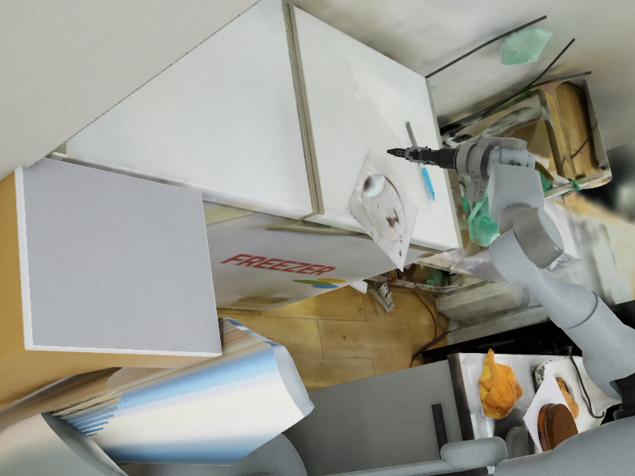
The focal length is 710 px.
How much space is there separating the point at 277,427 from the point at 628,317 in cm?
180.6

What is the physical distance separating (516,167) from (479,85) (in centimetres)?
92.2

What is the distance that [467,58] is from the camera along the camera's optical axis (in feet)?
6.865

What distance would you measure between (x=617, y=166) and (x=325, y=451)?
1.729m

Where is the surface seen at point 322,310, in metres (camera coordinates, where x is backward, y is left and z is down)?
(-2.668, -0.018, 0.274)

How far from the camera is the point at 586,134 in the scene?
209.4 centimetres

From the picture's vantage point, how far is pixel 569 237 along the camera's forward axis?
2.788 metres

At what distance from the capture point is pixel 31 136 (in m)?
0.927

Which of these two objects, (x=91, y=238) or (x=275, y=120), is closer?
(x=91, y=238)

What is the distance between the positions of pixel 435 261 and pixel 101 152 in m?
1.798

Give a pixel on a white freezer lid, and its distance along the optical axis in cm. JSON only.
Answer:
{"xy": [361, 93], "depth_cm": 177.3}

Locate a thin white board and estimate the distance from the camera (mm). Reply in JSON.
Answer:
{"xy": [545, 393], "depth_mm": 1853}

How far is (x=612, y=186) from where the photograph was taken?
2.889m

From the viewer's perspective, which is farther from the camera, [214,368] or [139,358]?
[214,368]

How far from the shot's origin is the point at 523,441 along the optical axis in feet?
6.113

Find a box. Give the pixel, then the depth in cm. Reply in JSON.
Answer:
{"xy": [65, 251], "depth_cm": 101.4}

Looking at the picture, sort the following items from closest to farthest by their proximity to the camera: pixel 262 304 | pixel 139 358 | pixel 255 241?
pixel 139 358 < pixel 255 241 < pixel 262 304

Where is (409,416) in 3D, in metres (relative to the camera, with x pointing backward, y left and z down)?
(-1.908, -0.249, 0.486)

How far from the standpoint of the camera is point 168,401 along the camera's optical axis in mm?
1277

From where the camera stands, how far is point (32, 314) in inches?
37.38
